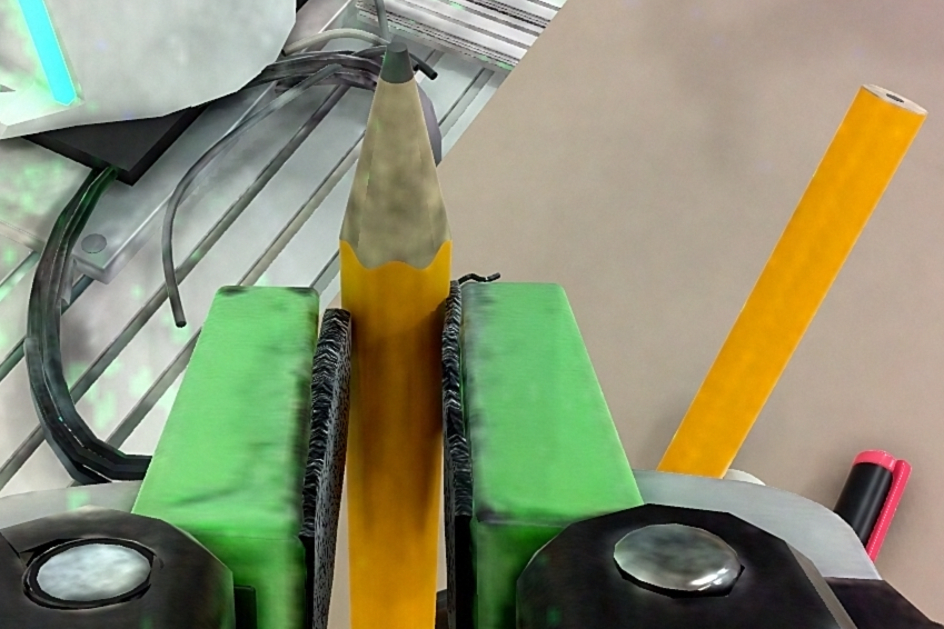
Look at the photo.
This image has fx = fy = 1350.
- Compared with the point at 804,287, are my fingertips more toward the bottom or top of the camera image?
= bottom
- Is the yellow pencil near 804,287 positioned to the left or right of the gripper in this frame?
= right
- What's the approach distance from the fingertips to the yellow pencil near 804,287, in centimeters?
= 4.9
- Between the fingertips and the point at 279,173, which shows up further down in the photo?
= the fingertips
